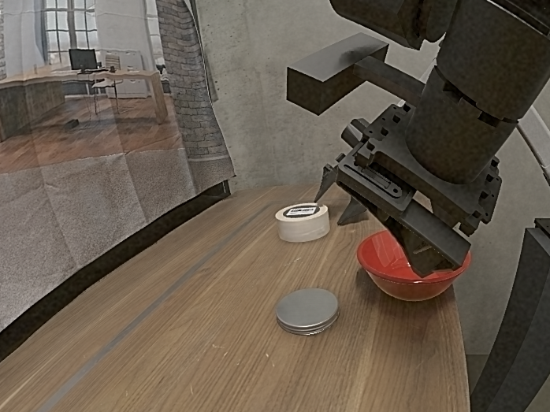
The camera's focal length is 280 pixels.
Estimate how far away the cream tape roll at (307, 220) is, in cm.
59.8
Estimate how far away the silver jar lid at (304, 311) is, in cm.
35.4
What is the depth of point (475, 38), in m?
0.07
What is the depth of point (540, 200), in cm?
70.4
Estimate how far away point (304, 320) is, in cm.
33.4
